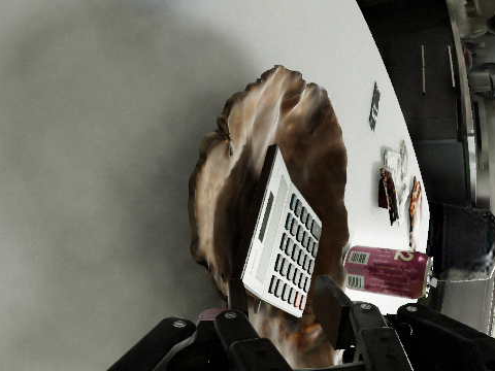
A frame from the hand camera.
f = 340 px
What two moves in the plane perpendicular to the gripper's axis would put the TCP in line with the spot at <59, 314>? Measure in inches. 4.8in to the left, 0.8in down.
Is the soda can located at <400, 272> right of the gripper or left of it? Right.
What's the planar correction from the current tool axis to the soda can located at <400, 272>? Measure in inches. 8.0in to the right, 3.3in down.
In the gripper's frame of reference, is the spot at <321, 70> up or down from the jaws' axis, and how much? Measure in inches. 6.7in up.
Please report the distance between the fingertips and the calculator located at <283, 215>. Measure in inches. 4.3in.
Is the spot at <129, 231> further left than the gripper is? Yep.
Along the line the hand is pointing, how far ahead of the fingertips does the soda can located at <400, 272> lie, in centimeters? 20.5cm.
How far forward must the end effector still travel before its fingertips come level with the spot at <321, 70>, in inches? 10.3in.
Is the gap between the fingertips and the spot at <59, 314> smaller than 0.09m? Nope.
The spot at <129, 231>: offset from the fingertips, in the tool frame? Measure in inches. 3.4in to the left, 0.8in up, 1.9in forward.
